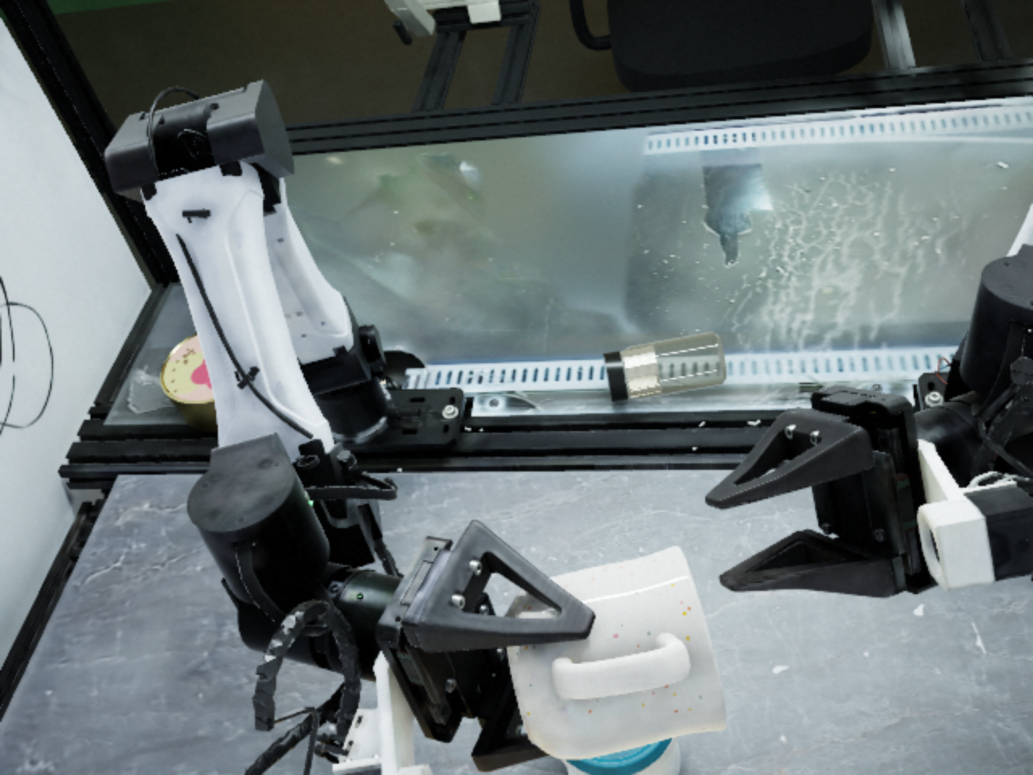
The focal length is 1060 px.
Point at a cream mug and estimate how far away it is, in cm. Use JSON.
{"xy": [622, 687], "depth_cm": 45.8}
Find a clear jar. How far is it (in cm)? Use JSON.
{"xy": [698, 360], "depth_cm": 95.7}
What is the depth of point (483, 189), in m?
1.27
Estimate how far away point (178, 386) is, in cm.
105.6
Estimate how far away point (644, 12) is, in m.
2.07
